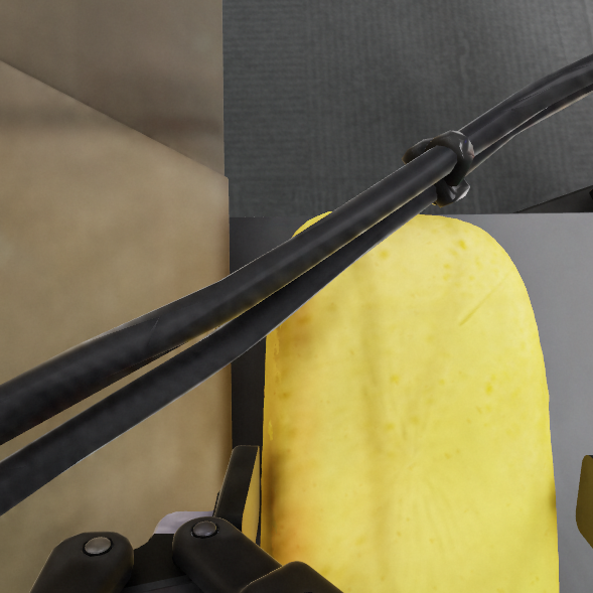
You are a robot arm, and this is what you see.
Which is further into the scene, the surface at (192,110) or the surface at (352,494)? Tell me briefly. The surface at (192,110) is more distant.
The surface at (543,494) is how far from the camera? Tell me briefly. 5.7 inches.
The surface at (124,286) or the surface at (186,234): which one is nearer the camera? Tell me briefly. The surface at (124,286), by the look of it.
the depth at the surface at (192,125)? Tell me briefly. It's about 7.8 inches away.
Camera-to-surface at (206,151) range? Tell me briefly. It's 8.0 inches away.
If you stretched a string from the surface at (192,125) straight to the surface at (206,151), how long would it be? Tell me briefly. Just about 0.4 inches.
